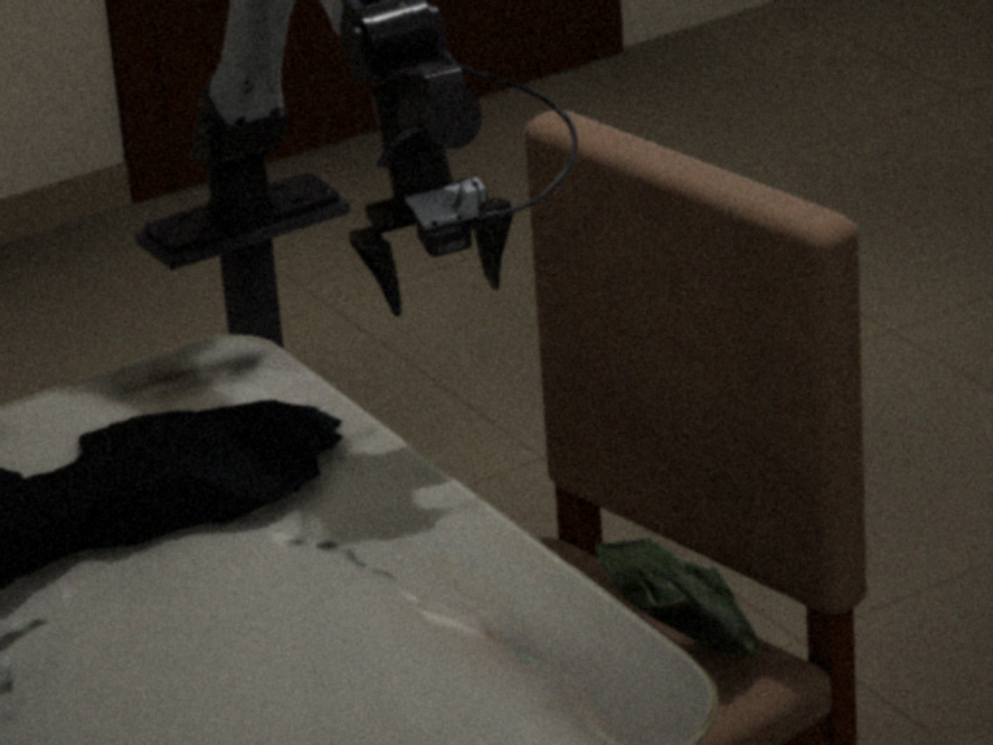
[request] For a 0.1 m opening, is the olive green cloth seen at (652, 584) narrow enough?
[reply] yes
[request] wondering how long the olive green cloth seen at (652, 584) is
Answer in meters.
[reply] Roughly 0.19 m.
